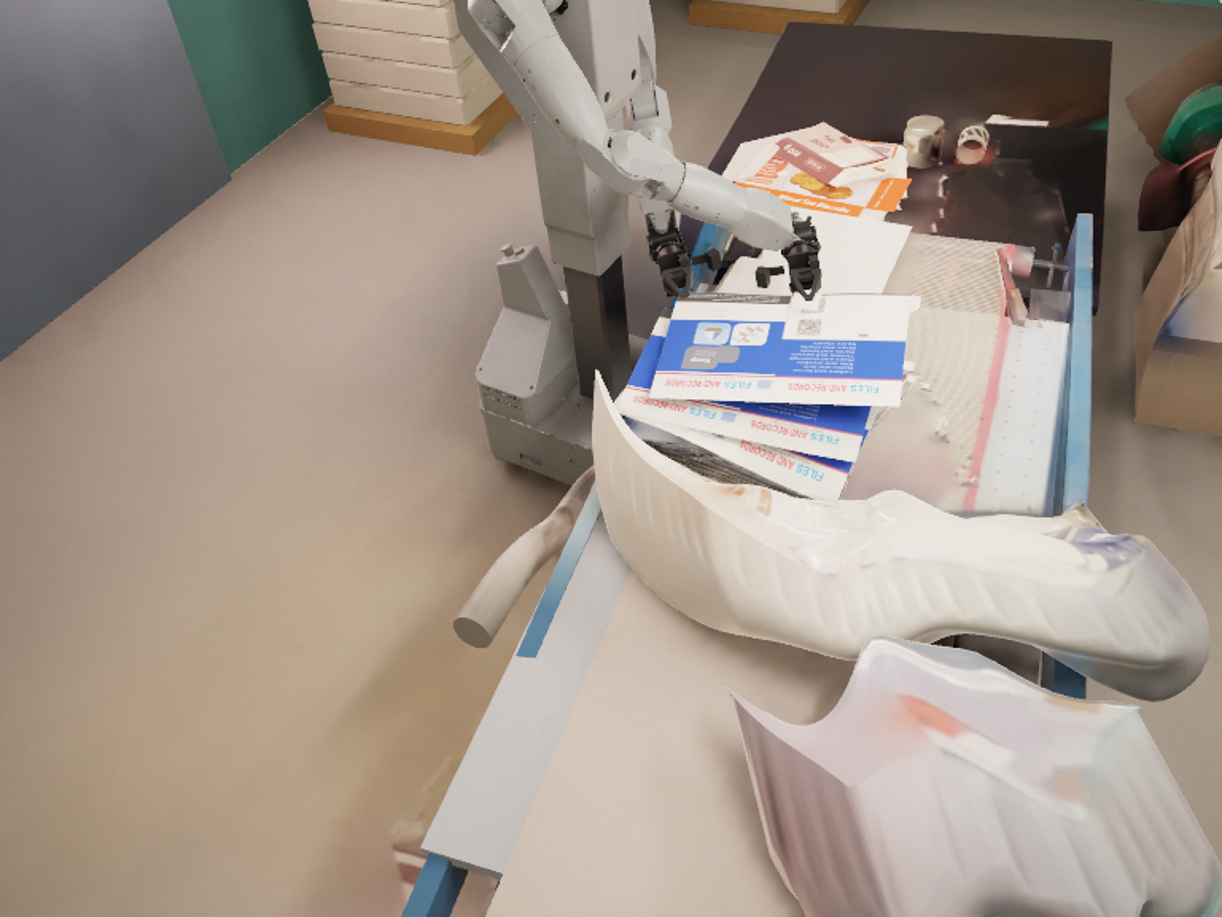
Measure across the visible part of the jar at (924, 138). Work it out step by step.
Physical size ≈ 15.3 cm
Edge pixels: (924, 116), (924, 168)
Size in pixels = 168 − 116 = 52 px
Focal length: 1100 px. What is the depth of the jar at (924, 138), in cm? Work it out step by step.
Distance = focal length × physical size ÷ size in pixels = 1100 × 15.3 ÷ 52 = 323.7 cm
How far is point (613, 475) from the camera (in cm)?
208.2
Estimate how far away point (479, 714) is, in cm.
277.2
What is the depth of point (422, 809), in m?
2.60
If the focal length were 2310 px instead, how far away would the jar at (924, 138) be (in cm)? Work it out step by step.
Distance = focal length × physical size ÷ size in pixels = 2310 × 15.3 ÷ 52 = 679.7 cm
